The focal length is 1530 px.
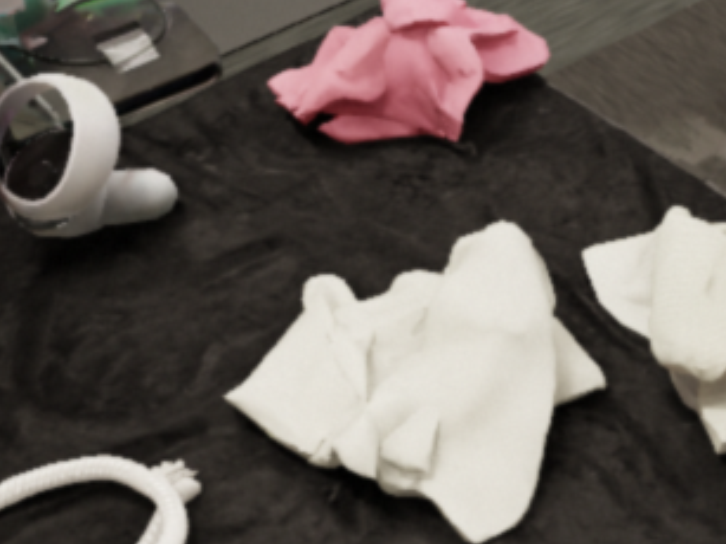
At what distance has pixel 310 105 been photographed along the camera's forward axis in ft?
3.59

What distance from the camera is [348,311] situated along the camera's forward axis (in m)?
0.96

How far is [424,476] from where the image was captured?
0.86 meters

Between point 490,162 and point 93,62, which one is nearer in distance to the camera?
point 490,162

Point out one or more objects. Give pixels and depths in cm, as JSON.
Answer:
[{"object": "controller", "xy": [76, 169], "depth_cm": 95.2}, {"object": "white towel", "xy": [467, 344], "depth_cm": 87.8}, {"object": "pink shirt", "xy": [403, 53], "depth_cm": 108.3}]

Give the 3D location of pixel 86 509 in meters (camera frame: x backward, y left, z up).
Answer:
(-0.891, 0.161, -0.138)

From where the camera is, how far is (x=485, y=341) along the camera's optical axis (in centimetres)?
87.1

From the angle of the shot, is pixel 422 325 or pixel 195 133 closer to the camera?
pixel 422 325

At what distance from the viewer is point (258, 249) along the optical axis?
3.440 ft

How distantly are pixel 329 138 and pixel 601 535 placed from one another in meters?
0.42

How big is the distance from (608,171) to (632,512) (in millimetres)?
300

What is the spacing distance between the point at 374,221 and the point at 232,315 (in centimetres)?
12.6

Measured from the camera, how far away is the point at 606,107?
2624mm

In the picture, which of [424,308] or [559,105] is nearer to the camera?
[424,308]

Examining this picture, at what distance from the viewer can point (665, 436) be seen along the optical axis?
88.9cm

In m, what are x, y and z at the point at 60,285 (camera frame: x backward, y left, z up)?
(-1.038, 0.204, -0.009)

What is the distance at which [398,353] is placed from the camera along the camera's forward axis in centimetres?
92.2

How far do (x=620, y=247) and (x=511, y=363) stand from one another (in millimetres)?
181
